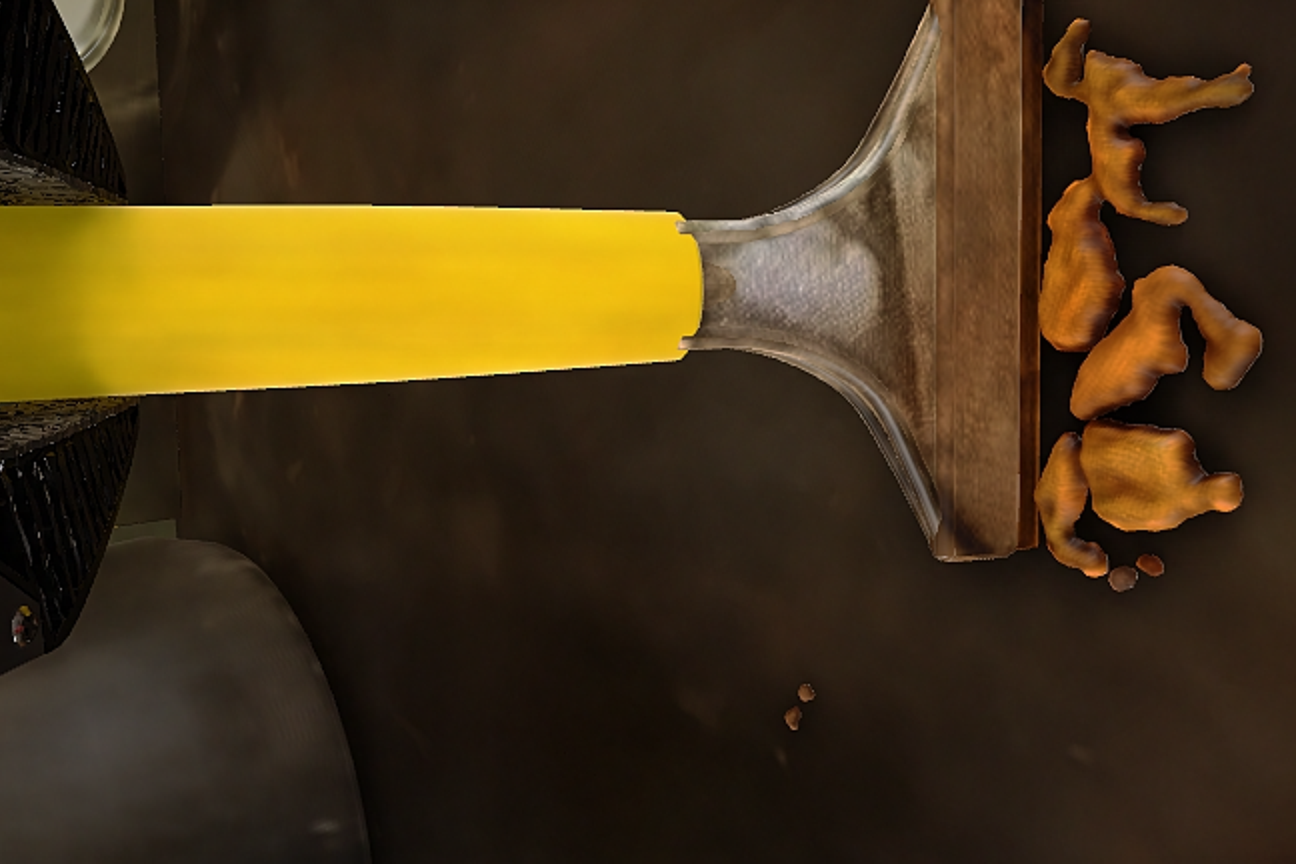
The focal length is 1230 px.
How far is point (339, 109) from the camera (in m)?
0.411
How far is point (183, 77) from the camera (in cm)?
51.1
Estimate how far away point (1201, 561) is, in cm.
20.1
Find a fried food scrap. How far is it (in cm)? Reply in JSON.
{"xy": [1143, 467], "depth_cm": 20.0}
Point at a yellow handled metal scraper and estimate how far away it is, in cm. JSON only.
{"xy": [47, 307], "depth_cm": 16.3}
